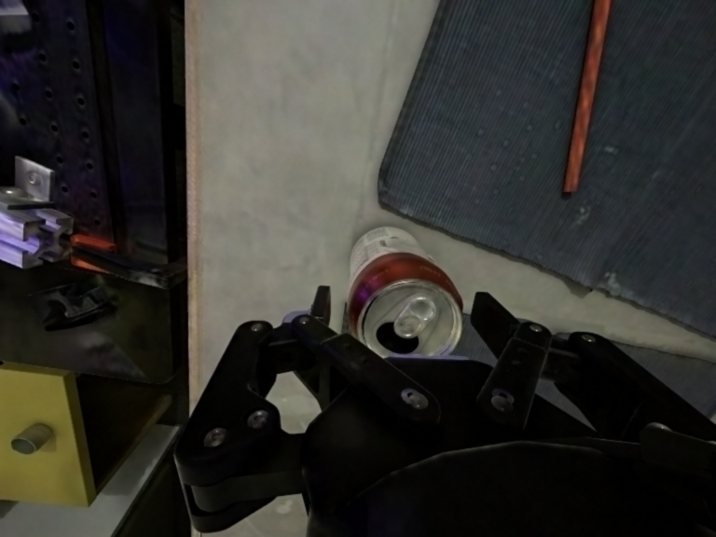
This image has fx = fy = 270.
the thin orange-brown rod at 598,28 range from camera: 7 inches.
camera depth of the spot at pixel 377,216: 9 inches.
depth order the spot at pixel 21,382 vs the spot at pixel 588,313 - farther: The spot at pixel 21,382.
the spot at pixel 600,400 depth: 4 inches.
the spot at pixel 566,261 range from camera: 10 inches.
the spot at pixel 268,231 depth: 10 inches.
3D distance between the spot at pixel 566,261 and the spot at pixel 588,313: 3 inches.
